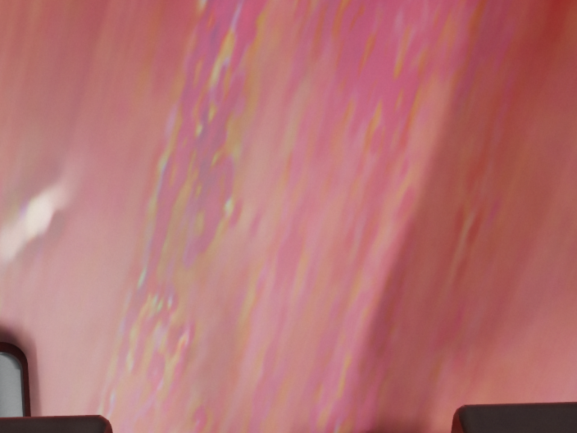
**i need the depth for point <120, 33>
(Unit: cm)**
17.8 cm.

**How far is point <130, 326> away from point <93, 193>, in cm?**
2.6 cm.

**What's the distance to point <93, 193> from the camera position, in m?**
0.185 m.

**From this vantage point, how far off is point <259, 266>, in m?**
0.186 m.

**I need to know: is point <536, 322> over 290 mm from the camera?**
No.

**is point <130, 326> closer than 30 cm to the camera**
Yes.

